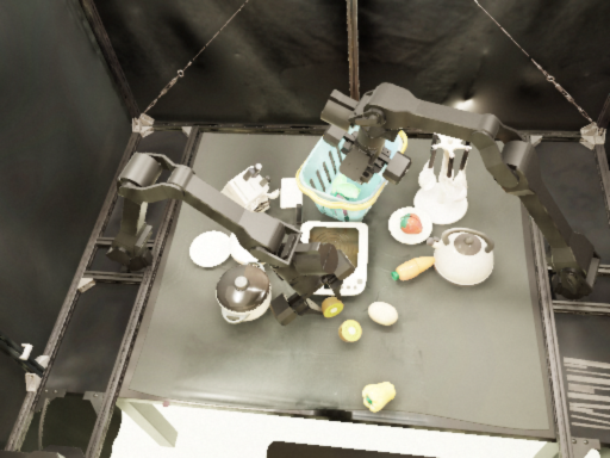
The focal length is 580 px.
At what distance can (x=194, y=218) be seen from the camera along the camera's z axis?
4.622 ft

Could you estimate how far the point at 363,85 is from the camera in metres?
1.406

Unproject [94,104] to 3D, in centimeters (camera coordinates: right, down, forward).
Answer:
(-50.2, -29.7, 138.0)

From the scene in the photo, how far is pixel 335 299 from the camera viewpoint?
3.935 ft

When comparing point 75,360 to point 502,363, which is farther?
point 75,360

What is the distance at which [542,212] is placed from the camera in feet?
3.423

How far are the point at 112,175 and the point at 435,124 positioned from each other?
889mm

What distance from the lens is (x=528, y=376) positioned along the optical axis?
111.7cm

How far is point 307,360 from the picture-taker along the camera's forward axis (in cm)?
117.3

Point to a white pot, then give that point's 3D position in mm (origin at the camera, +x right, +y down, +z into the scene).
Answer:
[237, 315], at (-139, 178, 1192)

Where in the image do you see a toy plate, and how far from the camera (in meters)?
(213,249), 1.349 meters

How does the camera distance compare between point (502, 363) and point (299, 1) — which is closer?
point (502, 363)

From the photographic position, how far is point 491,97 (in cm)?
138.8

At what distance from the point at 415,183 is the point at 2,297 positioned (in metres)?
0.931

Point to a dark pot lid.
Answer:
(247, 283)

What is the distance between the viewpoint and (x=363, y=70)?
1.370 m

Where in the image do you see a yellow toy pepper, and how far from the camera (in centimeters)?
[386, 390], 108.4 centimeters

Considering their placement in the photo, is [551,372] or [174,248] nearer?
[551,372]

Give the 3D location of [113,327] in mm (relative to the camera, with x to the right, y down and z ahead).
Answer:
(-416, 214, 1258)

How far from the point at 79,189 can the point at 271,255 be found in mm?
600

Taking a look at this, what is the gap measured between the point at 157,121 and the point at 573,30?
1048mm
